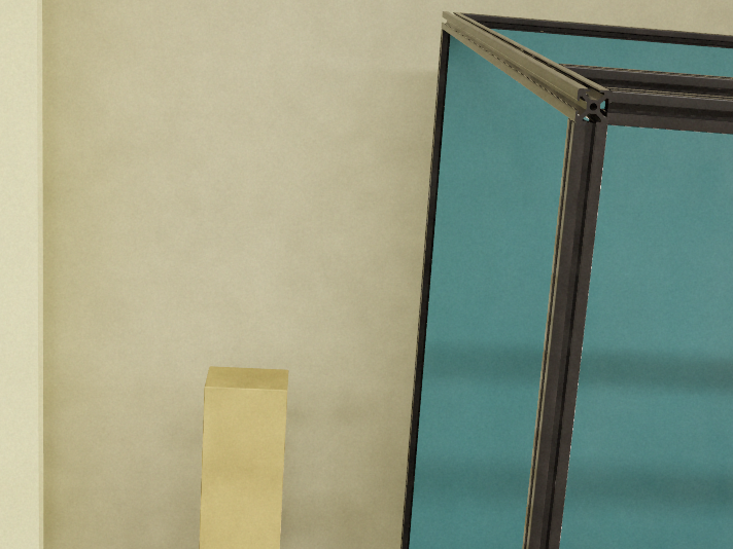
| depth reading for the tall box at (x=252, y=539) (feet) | 5.1 |
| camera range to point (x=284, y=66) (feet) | 5.4 |
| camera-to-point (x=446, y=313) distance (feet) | 4.9 |
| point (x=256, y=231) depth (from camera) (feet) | 5.5 |
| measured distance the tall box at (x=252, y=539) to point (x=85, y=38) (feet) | 2.2 |
